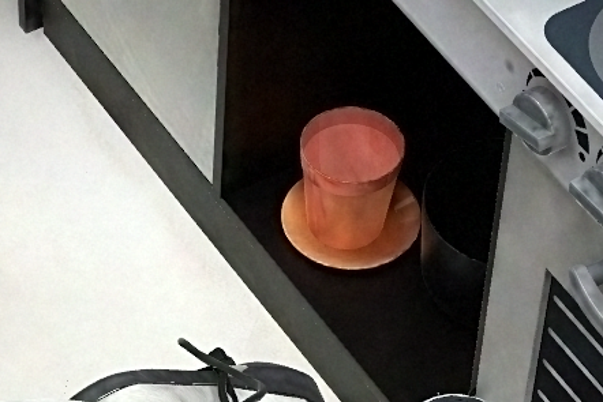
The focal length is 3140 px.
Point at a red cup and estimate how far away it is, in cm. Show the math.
Position in the image: (339, 211)
Edges: (352, 106), (352, 249)
Size in pixels = 249 - 106 = 143 px
True size ≈ 10.4 cm
Distance from the camera = focal length · true size / size in pixels = 3140 · 10.4 / 143 = 228.4 cm
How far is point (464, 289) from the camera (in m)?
2.197
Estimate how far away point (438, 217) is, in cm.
226.8
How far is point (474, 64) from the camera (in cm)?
190.9
